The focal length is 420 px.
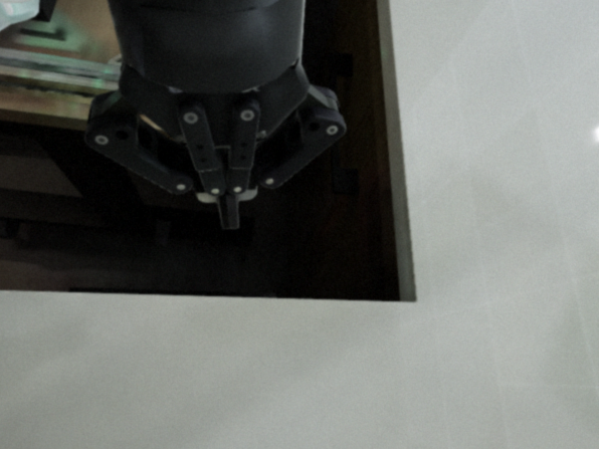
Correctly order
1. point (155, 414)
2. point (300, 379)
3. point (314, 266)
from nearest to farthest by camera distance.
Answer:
point (155, 414)
point (300, 379)
point (314, 266)

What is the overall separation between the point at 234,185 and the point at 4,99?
44.5cm

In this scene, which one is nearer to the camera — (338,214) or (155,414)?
(155,414)

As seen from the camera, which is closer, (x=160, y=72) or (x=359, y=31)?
(x=160, y=72)

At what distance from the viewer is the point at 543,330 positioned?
1.288 ft

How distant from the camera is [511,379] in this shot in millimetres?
372

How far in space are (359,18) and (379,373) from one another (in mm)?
470

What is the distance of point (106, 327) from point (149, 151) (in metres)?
0.182

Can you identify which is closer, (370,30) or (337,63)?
(370,30)

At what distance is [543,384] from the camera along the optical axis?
14.77 inches

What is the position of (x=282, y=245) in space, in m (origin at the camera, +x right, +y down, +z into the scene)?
(-0.051, 0.065, 1.286)

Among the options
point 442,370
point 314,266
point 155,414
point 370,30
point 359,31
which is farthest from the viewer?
point 314,266

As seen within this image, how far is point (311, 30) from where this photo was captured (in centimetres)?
112.4

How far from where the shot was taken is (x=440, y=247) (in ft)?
1.324

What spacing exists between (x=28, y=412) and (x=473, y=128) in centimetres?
48.2

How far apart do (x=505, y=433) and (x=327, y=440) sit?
0.155 metres

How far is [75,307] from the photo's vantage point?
332 mm

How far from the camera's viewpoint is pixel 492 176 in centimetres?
44.2

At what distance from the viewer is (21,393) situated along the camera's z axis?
306mm

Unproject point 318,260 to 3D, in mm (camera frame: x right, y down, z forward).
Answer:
(34, 66, 761)

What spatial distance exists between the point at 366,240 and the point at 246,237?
0.669 metres

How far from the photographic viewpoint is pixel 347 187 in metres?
0.533

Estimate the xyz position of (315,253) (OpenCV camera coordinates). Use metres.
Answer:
(0.030, 0.055, 0.792)
